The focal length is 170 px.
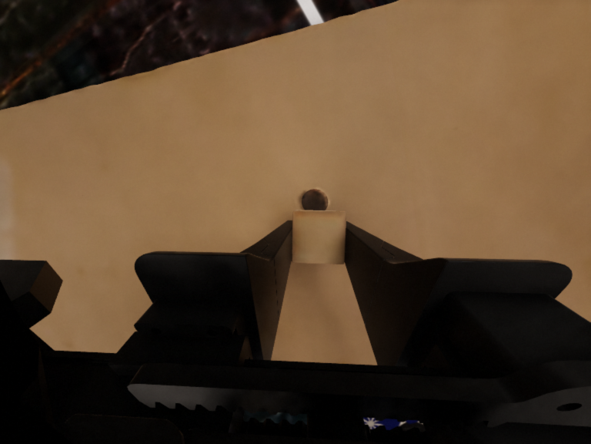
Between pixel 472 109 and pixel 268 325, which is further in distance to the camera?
pixel 472 109

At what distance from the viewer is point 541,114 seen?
12.9 cm

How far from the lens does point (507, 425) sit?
3.3 cm

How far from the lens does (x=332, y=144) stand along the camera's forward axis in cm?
13.9

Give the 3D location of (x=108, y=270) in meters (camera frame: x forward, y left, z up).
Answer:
(0.152, 0.165, -0.042)

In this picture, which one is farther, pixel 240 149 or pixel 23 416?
pixel 240 149

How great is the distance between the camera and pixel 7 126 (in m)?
0.145

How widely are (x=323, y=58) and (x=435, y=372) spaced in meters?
0.187

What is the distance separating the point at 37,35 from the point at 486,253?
41.3cm

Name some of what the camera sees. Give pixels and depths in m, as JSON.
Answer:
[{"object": "wooden block", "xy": [325, 246], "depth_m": 0.097}]

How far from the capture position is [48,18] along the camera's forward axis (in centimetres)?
14.3

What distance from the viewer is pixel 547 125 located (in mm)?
129

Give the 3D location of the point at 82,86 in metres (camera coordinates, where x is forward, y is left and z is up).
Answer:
(0.148, 0.182, 0.116)

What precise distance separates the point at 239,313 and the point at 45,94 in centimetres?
26.4

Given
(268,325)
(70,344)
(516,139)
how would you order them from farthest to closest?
(70,344)
(516,139)
(268,325)

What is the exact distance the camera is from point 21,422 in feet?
0.027

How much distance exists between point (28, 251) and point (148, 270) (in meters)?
0.229

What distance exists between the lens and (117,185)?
0.147m
